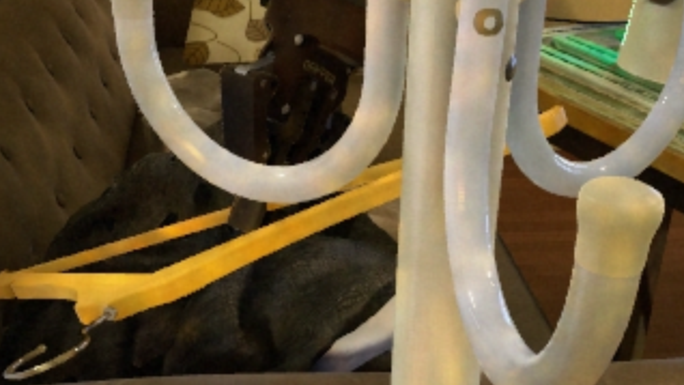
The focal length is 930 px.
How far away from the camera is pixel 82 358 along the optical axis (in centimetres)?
74.4

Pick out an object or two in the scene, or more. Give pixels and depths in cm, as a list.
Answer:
- white coat rack (448, 297): 35.5 cm
- wooden clothes hanger (194, 272): 48.8 cm

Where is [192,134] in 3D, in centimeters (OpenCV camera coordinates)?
(-6.3, -2.4, 40.0)

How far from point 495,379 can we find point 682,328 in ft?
6.210

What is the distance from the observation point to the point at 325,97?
61.3cm

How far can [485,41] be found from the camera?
0.966 ft

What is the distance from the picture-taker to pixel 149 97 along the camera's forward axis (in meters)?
0.399

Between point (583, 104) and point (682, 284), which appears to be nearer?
point (583, 104)

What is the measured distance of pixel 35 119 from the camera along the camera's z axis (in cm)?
128.3

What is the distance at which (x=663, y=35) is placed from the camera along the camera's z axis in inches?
39.47

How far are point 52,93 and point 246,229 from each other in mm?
857

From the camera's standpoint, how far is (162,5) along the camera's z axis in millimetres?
2196

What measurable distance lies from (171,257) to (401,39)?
50.7 cm

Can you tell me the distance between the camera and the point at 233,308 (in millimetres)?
725

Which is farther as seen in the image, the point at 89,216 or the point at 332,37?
the point at 89,216

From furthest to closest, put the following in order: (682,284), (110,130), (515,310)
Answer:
(682,284) → (110,130) → (515,310)

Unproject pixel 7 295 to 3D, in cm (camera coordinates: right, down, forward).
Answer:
(-23.2, 7.2, 66.5)

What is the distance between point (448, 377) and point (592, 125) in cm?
76.9
